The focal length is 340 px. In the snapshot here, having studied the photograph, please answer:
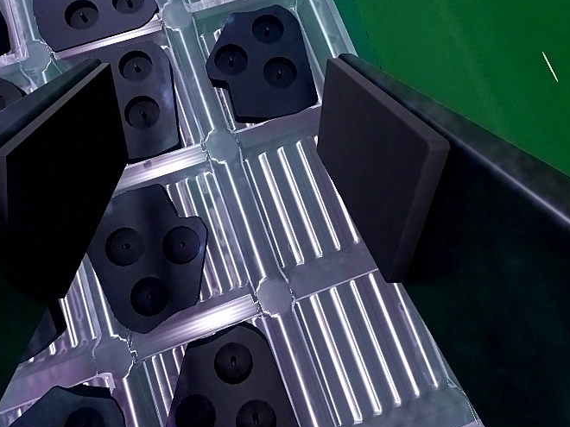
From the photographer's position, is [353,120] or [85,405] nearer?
[353,120]

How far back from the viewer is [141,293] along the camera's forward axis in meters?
0.12

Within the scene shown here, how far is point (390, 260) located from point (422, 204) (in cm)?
1.3

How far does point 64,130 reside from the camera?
0.180ft

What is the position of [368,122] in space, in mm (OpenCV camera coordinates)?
(15, -18, 67)

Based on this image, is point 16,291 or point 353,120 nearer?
point 16,291

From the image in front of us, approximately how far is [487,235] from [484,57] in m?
0.15

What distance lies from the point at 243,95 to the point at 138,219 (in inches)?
2.40

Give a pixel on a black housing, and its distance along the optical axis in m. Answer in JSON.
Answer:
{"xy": [239, 59], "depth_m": 0.131}

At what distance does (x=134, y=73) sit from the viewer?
12.4cm

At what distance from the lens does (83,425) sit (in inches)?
4.56

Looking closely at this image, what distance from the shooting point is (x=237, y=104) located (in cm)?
12.6

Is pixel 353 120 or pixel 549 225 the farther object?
pixel 353 120

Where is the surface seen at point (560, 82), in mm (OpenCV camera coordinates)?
(122, -61, 165)

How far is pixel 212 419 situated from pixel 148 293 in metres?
0.05

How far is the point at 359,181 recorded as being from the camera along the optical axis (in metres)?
0.07

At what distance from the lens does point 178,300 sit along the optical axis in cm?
11.9

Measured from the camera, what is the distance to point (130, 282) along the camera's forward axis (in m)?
0.12
